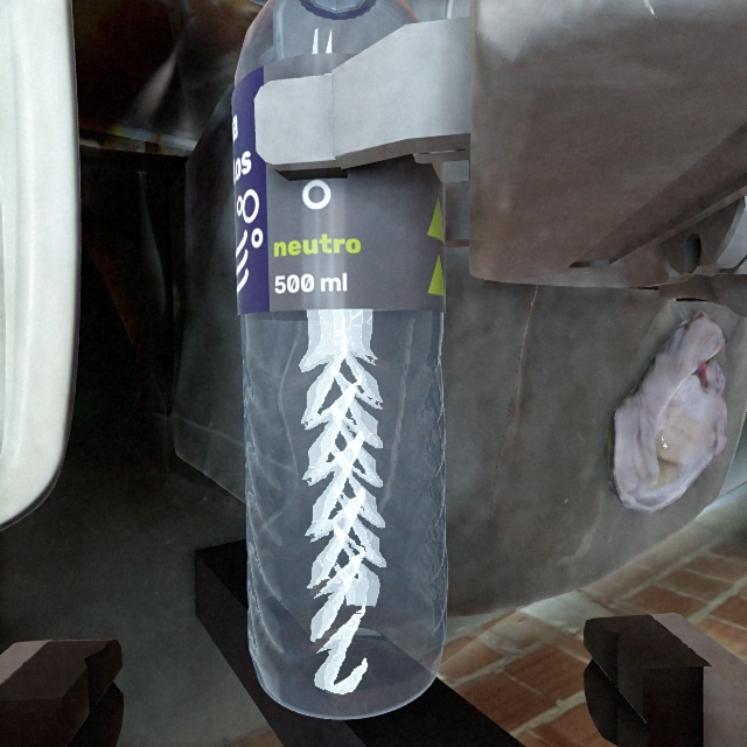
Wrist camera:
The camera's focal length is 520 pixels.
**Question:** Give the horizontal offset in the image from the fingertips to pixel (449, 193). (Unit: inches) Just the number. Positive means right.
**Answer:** 1.4

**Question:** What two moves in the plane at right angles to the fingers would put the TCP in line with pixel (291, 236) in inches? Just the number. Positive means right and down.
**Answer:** (-0.6, -3.2)

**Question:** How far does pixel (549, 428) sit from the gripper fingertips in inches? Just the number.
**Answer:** 15.8

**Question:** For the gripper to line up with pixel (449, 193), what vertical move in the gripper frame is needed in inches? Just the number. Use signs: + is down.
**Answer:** -4.4

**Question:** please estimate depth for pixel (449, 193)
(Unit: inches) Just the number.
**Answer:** 7.4

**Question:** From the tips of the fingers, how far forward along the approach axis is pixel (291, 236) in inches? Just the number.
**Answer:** 1.7

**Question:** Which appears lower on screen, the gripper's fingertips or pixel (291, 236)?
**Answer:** the gripper's fingertips

